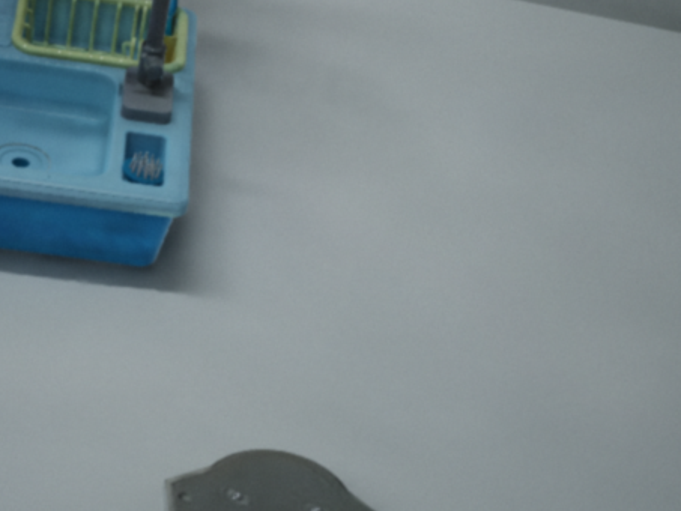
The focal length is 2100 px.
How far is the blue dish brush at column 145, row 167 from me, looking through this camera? Estimated at 6.6 feet.
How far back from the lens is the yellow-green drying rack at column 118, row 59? It's roughly 7.1 feet from the lens.
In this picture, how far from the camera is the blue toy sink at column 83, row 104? Depth: 7.1 feet.
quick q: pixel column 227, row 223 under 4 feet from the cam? No.
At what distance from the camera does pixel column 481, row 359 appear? 6.7 feet or so.
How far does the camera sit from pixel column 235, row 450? Pixel column 235, row 450 sits about 6.1 feet away.
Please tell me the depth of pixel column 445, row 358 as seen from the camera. 6.7 feet, roughly.
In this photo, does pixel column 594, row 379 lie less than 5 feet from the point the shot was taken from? No.
